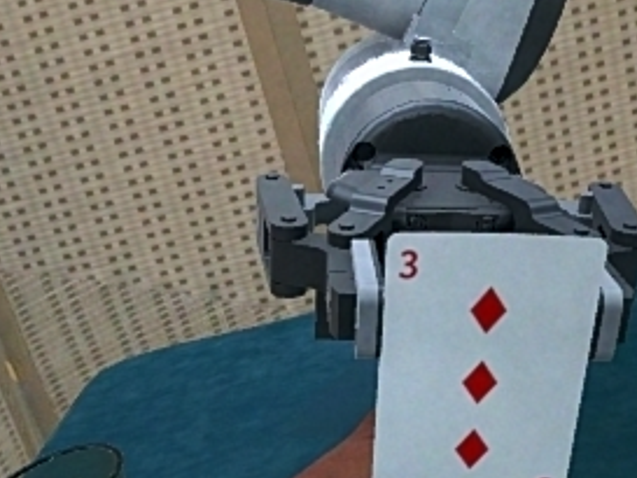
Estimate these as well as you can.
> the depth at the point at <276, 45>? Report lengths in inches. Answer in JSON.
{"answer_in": 41.6}
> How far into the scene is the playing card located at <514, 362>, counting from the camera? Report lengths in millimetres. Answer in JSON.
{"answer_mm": 218}
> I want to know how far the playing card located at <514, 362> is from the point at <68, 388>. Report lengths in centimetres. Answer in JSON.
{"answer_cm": 109.8}
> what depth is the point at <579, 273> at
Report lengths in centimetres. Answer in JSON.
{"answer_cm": 20.8}
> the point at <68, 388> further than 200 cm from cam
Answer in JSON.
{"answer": false}
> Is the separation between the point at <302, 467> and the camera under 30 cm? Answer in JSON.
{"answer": false}
